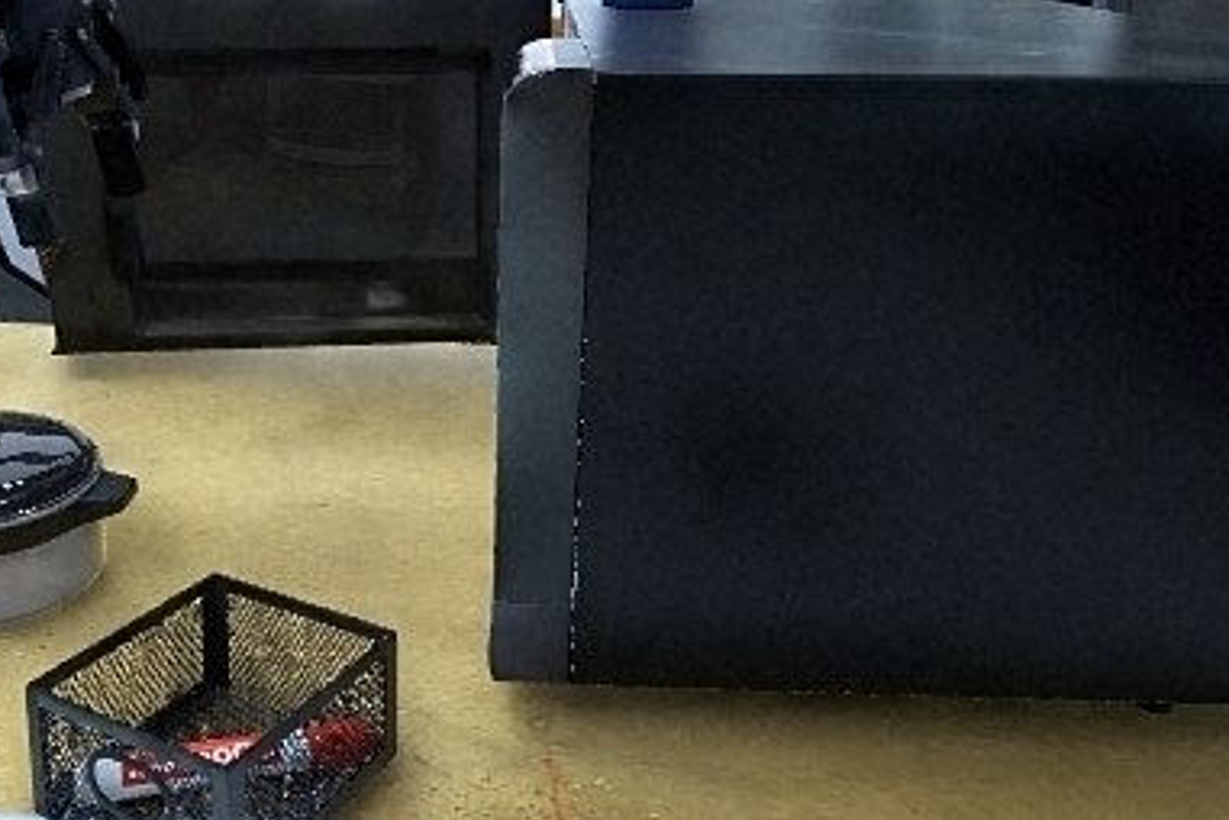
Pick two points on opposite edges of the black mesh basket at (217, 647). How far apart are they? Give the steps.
Physical size: about 12.5 cm
Edges: (77, 655), (357, 792)
Apparent size = sqrt((357 - 77)^2 + (792 - 655)^2) = 312 px
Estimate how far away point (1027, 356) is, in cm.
47.0
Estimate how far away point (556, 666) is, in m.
0.53
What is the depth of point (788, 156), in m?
0.45
